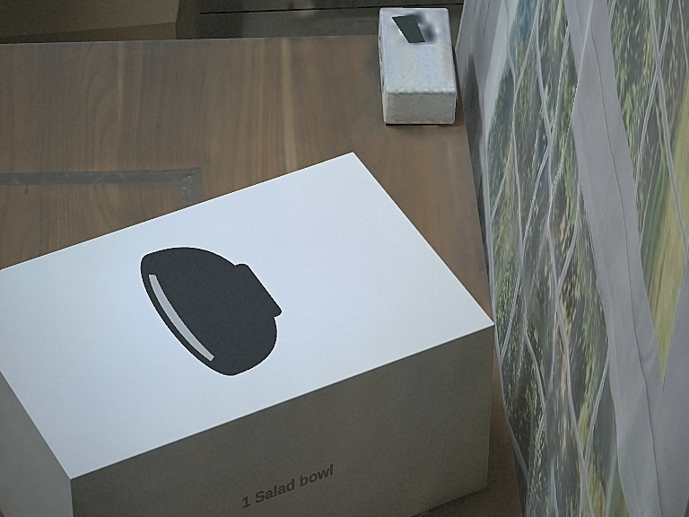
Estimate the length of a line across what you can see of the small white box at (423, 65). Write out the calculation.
Physical span ~ 7.5 cm
Opposite edges: (380, 68), (453, 63)
Span in pixels = sqrt((453 - 380)**2 + (68 - 63)**2) = 73 px
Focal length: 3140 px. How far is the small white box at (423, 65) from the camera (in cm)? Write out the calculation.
Depth = focal length * physical span / span in pixels = 3140 * 7.5 / 73 = 322.6 cm
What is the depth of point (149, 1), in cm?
426.0
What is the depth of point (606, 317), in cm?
235.2
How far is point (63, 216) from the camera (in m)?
3.043
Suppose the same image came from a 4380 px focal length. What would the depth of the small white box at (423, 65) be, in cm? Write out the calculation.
Depth = focal length * physical span / span in pixels = 4380 * 7.5 / 73 = 450.0 cm
